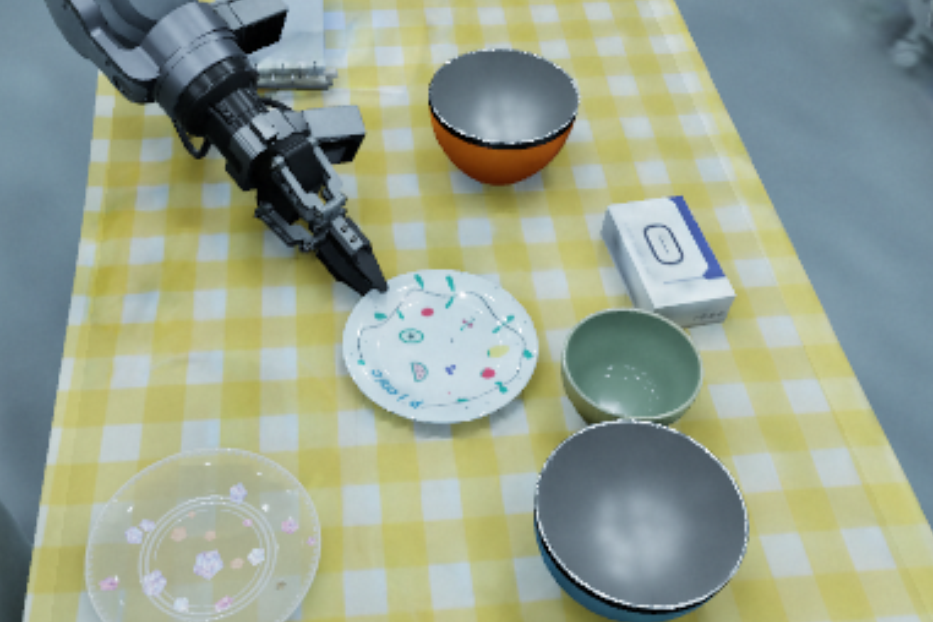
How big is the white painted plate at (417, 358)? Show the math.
Physical size: about 14.1 cm
Edges: (342, 346), (538, 346)
Size in the image = 538 - 342 = 196 px
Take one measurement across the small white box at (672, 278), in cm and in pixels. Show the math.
Physical size: about 11.2 cm
Edges: (632, 203), (698, 325)
Size in the image = sqrt((698 - 632)^2 + (325 - 203)^2) = 139 px
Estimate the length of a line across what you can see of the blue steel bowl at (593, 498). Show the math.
Physical size: about 12.5 cm
Edges: (533, 521), (748, 521)
Size in the image = 748 - 533 = 215 px
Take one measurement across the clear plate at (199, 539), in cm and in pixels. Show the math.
Physical size: about 14.4 cm
Edges: (86, 554), (320, 554)
Size in the image = 320 - 86 = 234 px
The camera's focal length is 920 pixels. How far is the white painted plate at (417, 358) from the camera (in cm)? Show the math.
Depth = focal length * physical size / size in the image = 920 * 14.1 / 196 = 66.2 cm
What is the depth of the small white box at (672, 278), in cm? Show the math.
Depth = focal length * physical size / size in the image = 920 * 11.2 / 139 = 74.1 cm
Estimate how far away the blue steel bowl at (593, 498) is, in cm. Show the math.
Depth = focal length * physical size / size in the image = 920 * 12.5 / 215 = 53.5 cm
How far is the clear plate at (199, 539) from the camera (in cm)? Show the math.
Depth = focal length * physical size / size in the image = 920 * 14.4 / 234 = 56.6 cm
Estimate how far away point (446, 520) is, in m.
0.599
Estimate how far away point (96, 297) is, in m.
0.703
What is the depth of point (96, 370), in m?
0.663
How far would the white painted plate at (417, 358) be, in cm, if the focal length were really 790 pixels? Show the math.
Depth = focal length * physical size / size in the image = 790 * 14.1 / 196 = 56.8 cm
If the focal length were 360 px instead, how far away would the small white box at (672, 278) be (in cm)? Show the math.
Depth = focal length * physical size / size in the image = 360 * 11.2 / 139 = 29.0 cm
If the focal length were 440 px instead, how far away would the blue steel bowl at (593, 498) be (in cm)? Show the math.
Depth = focal length * physical size / size in the image = 440 * 12.5 / 215 = 25.6 cm
